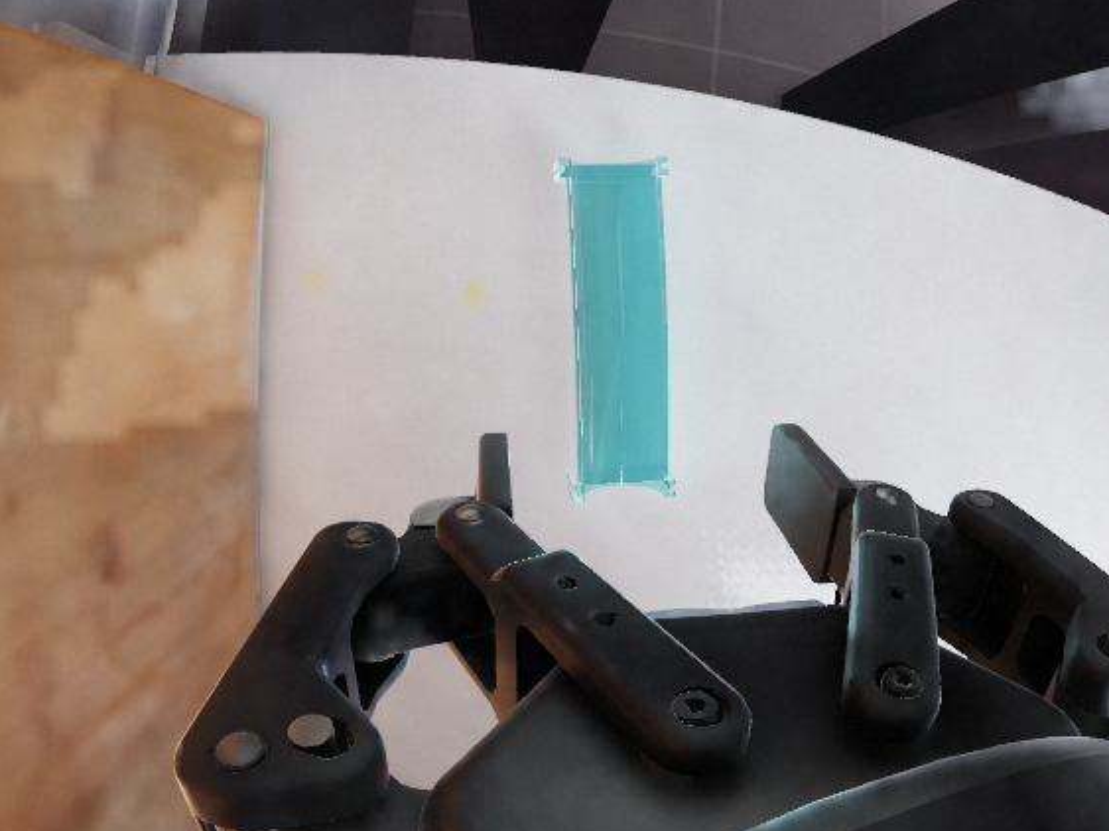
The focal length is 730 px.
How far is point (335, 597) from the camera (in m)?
0.10
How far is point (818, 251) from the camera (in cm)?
28.7
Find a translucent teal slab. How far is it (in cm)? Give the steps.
Location: (623, 253)
Edge pixels: (611, 163), (617, 486)
Span in pixels = √((617 - 611)² + (486 - 163)²) = 323 px
Real span ≈ 13.6 cm
Depth = focal length · real span / span in pixels = 730 · 13.6 / 323 = 30.7 cm
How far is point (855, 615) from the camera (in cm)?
8.3
